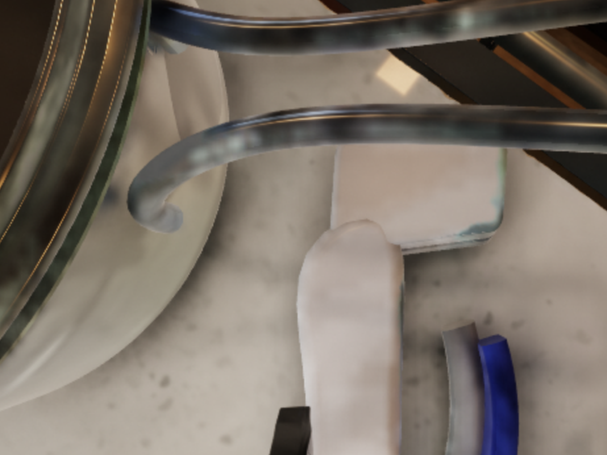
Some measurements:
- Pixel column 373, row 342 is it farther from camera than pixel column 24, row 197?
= Yes.
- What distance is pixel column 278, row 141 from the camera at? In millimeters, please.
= 99
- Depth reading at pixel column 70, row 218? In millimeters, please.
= 84
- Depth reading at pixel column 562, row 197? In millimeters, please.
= 192
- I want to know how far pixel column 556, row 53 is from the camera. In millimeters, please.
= 267
